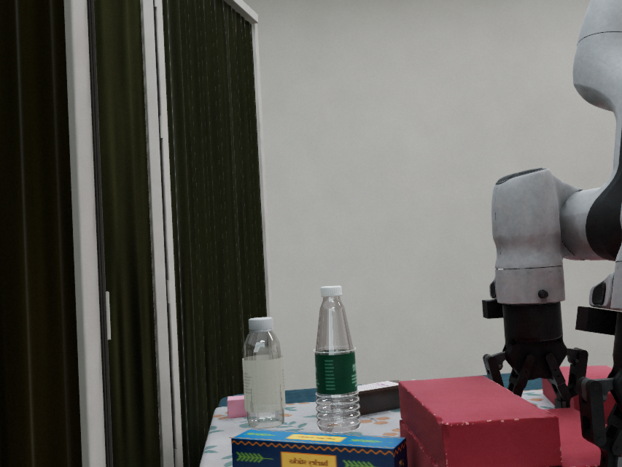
What's the camera depth reading for the clear water bottle at (337, 353)?
I'd say 983 millimeters.

What's the camera depth reading for pixel (54, 163)?
I'd say 569 millimeters.

What's the camera depth reading for pixel (164, 322)?
I'd say 1253 millimeters.

What's the camera depth reading for pixel (596, 241)?
I'd say 802 millimeters.

What's the camera depth reading for pixel (179, 92)?
I'd say 1373 millimeters.

What's the camera depth reading for pixel (214, 338)?
I'd say 1454 millimeters.

Give me the depth of pixel (241, 204).
It's 1645 millimeters away.

Measure pixel (164, 322) to the clear water bottle at (337, 353), straight line.
They're about 418 millimeters apart.

